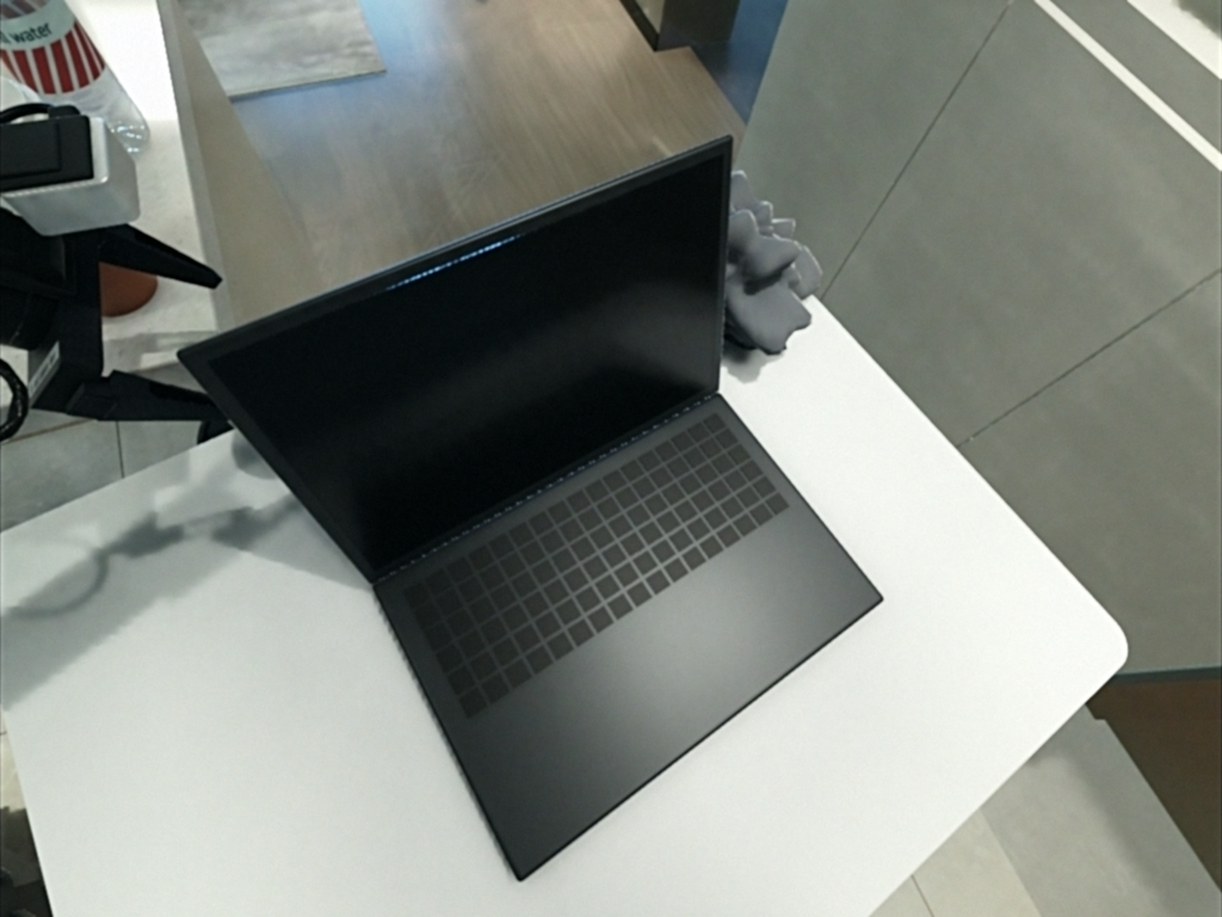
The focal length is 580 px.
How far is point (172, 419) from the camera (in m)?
0.341
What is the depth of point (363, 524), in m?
0.419
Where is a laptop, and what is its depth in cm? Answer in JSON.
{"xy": [654, 621], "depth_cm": 47.1}
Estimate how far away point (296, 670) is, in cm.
45.0
